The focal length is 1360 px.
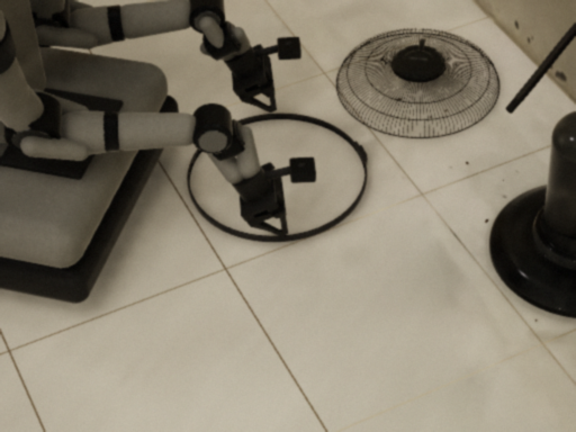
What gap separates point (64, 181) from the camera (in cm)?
222.3

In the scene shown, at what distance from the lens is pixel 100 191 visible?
223.1 cm

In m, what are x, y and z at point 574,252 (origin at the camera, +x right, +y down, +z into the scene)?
(0.472, 0.060, 2.241)

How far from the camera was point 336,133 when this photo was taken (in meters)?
2.571

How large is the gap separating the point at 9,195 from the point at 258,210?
406 millimetres

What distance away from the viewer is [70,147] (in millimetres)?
2137

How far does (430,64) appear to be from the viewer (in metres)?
2.610

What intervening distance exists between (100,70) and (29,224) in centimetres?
38.5

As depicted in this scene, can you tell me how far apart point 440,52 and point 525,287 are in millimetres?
605

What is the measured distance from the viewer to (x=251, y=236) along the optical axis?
7.794 ft

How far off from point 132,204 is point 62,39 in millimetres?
309

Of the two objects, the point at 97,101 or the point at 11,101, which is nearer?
the point at 11,101

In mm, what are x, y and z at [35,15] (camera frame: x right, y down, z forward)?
(-434, -345, 2334)

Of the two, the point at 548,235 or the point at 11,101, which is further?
the point at 548,235

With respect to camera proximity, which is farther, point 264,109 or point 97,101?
point 264,109

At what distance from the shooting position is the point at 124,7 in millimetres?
2389

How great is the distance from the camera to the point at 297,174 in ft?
7.353
